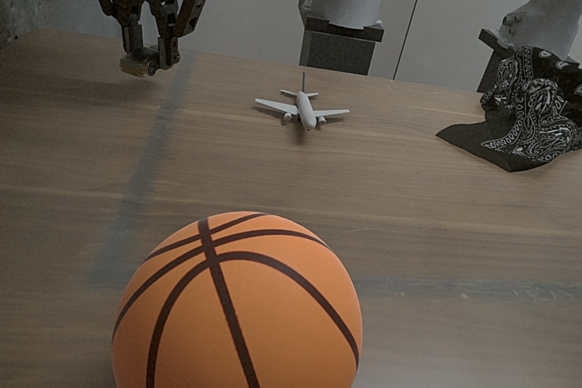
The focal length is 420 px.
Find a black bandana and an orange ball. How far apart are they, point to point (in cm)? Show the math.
Black bandana: pixel (525, 137), depth ~ 59.0 cm
Orange ball: pixel (261, 307), depth ~ 15.9 cm
Gap in the image plane ~ 32.4 cm
Depth gap = 59.0 - 15.9 = 43.1 cm
Distance = sqrt(gap in the image plane**2 + depth gap**2) = sqrt(32.4**2 + 43.1**2) = 53.9 cm
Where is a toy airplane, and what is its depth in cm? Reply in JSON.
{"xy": [302, 98], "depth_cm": 54.7}
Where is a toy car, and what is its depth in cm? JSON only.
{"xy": [141, 65], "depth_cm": 46.7}
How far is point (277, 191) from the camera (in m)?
0.406
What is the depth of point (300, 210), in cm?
38.9
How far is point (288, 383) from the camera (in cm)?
15.8
